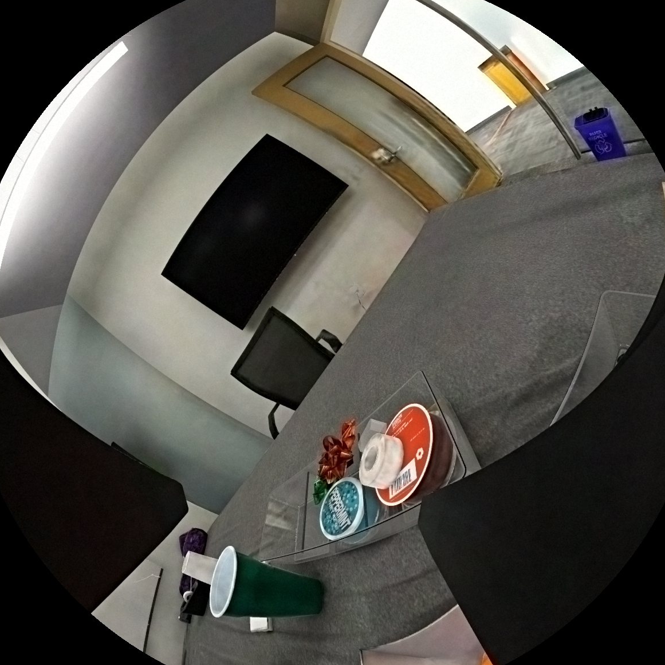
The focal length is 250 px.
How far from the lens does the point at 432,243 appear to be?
1.755 ft

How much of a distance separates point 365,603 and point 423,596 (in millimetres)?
75

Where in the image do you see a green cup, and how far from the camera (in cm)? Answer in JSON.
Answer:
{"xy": [255, 594], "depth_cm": 15.1}

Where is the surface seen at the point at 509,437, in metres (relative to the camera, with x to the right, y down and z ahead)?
(0.150, 0.089, 0.166)

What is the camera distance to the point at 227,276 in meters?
1.55

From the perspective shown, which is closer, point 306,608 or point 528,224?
point 306,608

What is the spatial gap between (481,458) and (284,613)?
270 mm

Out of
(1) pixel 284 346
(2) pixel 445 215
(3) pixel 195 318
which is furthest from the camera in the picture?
(3) pixel 195 318

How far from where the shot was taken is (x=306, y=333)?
4.350ft

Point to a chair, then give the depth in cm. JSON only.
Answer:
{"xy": [265, 360], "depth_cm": 135.2}

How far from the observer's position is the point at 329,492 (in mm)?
263

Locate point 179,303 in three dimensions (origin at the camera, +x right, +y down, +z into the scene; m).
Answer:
(-1.135, -0.217, 1.647)

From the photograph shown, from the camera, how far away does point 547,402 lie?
0.15m

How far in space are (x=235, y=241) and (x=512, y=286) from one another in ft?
5.32

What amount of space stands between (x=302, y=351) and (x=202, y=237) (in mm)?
1028

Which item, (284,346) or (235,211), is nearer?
(284,346)

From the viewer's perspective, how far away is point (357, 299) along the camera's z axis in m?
1.88

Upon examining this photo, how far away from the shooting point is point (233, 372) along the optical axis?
4.366 ft

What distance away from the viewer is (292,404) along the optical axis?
4.450 ft
